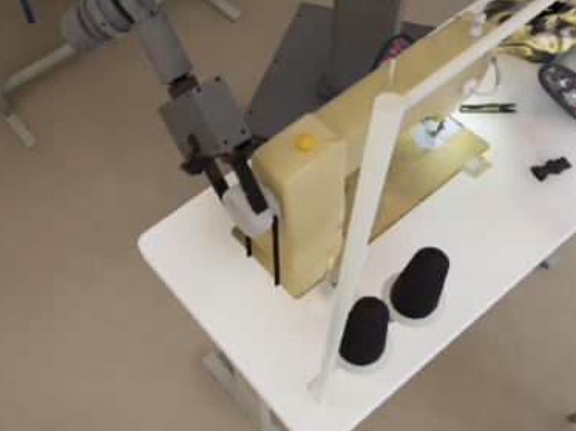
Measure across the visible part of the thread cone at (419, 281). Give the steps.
Physical size ≈ 5.7 cm
Endpoints: (398, 275), (443, 289)
Apparent size = √((443 - 398)² + (289 - 275)²) = 47 px
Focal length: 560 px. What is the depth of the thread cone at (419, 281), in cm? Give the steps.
Depth = focal length · physical size / apparent size = 560 · 5.7 / 47 = 67.9 cm
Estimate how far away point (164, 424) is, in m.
1.57
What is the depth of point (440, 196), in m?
0.99
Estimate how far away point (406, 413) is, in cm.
152.4
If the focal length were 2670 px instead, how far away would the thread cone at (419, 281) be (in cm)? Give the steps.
Depth = focal length · physical size / apparent size = 2670 · 5.7 / 47 = 323.8 cm
